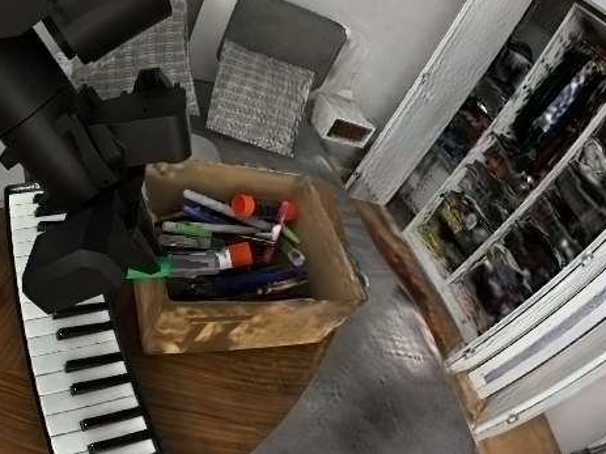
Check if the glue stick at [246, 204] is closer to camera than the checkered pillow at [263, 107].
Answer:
Yes
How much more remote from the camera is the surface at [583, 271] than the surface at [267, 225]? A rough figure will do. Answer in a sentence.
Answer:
Relative to the surface at [267, 225], the surface at [583, 271] is further back by 94 centimetres.
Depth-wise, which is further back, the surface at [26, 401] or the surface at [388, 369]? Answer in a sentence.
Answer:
Ranking the surface at [26, 401] and the surface at [388, 369] by depth, the farther comes out as the surface at [388, 369].
